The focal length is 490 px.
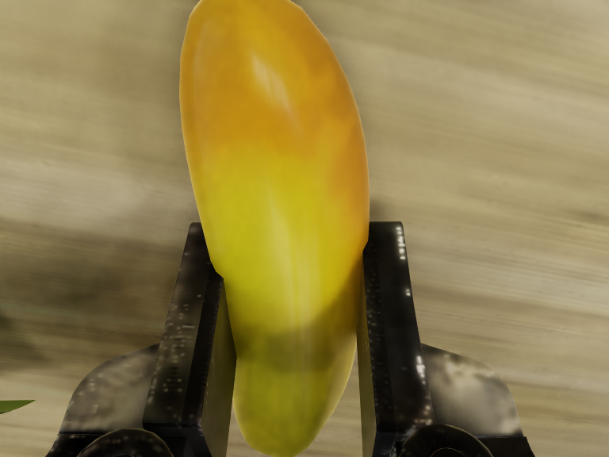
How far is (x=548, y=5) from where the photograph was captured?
0.08 meters

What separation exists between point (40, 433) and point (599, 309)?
0.18 metres

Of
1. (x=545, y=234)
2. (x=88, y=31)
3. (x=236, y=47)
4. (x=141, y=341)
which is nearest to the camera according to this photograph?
(x=236, y=47)

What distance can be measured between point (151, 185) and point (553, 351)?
0.12m

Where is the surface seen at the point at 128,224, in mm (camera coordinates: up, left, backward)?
(1, 39, -111)

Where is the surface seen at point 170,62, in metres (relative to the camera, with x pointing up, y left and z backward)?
(0.029, 0.023, -0.087)

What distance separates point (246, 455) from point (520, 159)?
14.7 cm

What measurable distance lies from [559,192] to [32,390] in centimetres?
15.9

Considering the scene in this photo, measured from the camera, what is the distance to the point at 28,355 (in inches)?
5.63

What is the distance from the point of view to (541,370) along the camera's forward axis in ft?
0.49

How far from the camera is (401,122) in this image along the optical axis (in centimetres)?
9.4

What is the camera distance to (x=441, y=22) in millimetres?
82

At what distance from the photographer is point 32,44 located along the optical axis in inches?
3.33

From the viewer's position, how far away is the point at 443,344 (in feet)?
0.46

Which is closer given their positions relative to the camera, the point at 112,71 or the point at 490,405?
the point at 490,405

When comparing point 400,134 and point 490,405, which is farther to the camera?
point 400,134

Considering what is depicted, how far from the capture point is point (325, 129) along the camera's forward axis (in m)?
0.06

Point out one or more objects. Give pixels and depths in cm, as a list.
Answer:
- yellow toy (247, 54): 5.4 cm
